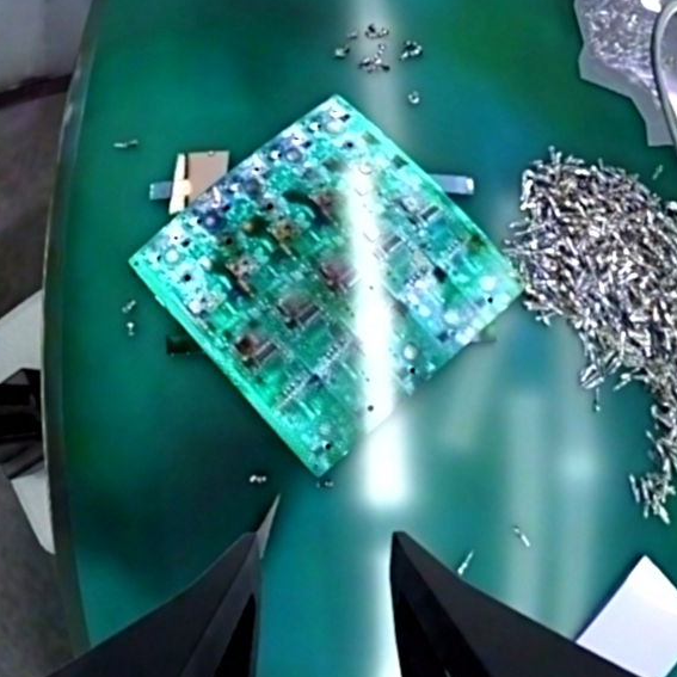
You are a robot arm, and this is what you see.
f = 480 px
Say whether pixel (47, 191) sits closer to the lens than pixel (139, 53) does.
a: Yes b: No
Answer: b
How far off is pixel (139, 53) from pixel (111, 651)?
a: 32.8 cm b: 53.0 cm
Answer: a
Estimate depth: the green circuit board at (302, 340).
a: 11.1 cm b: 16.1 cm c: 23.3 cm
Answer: c
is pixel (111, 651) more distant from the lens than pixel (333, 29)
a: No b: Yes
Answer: a
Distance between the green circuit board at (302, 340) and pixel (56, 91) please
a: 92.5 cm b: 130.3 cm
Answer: b
